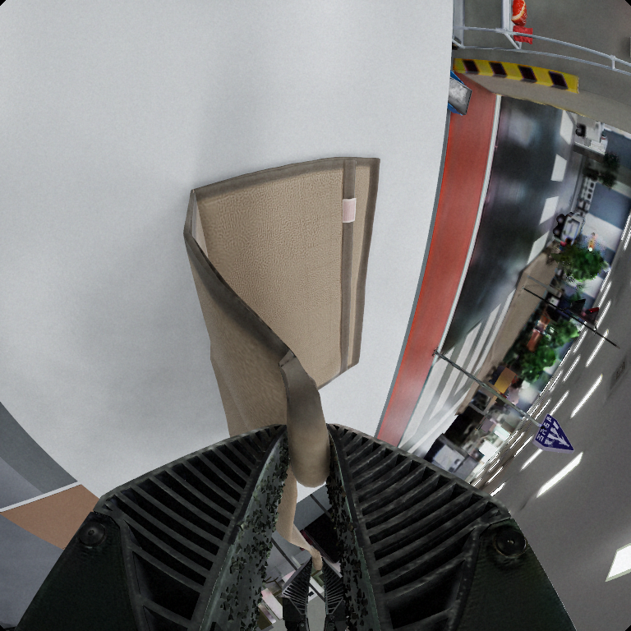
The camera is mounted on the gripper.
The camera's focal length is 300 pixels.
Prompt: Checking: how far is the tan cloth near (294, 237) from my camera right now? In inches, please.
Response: about 11.6 in

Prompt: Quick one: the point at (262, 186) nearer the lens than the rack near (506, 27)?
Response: yep

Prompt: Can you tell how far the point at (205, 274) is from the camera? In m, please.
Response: about 0.102 m

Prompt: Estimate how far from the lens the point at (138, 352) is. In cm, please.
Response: about 24.9 cm

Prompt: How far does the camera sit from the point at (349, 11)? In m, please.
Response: about 0.188 m

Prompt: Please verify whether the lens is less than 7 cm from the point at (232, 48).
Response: nope

